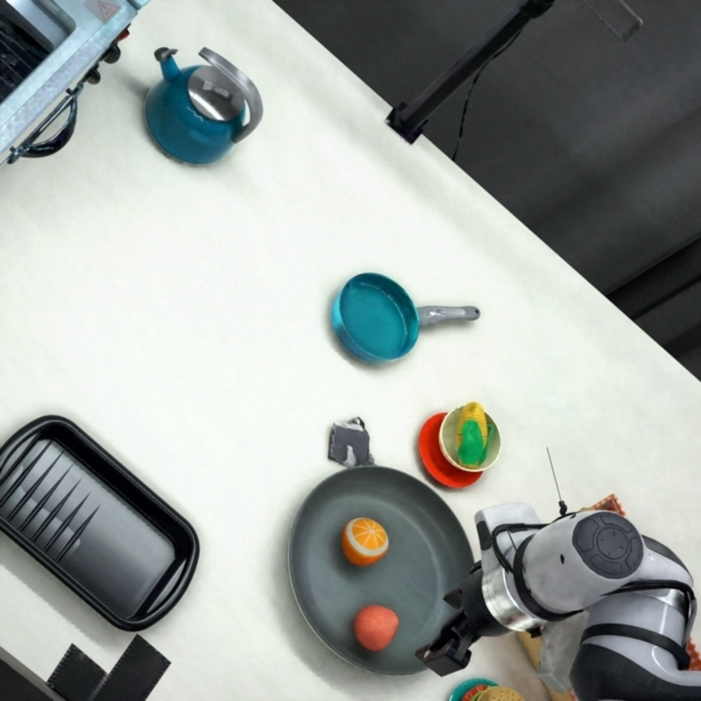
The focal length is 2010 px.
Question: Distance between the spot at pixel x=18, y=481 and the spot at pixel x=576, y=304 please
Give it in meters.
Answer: I get 0.84 meters.

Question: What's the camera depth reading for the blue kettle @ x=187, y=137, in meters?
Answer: 2.38 meters or so.

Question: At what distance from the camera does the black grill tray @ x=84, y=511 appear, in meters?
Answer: 2.20 meters.

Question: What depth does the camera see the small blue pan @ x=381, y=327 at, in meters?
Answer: Its depth is about 2.48 meters.

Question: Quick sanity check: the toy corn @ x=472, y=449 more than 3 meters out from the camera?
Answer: no

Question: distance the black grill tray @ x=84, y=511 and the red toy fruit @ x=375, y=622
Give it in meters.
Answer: Around 0.35 meters.

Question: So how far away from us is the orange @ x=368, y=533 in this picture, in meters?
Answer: About 2.31 meters from the camera.

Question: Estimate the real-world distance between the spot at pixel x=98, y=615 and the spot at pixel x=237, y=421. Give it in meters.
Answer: Somewhere around 0.30 meters.

